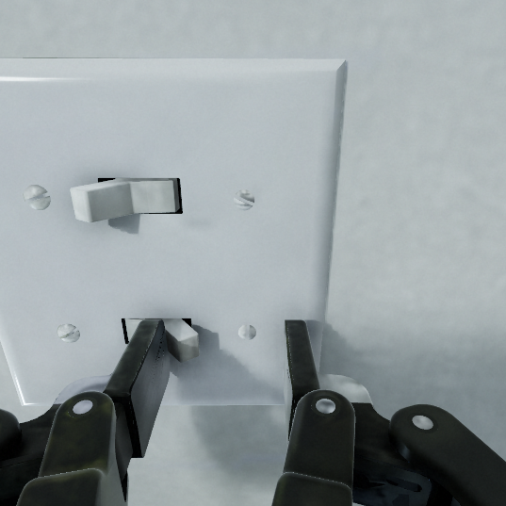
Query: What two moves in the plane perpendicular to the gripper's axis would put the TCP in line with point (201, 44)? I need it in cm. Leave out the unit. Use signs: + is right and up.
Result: [-0.4, +8.4]
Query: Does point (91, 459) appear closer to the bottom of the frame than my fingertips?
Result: yes
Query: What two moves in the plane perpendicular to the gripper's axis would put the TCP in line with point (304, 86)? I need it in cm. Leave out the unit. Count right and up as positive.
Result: [+2.3, +7.5]
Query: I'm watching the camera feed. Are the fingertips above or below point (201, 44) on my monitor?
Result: below
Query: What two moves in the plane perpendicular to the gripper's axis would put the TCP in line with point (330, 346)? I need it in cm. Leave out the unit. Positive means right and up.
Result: [+3.7, -0.9]
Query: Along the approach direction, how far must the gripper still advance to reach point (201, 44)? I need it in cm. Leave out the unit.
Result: 1.0
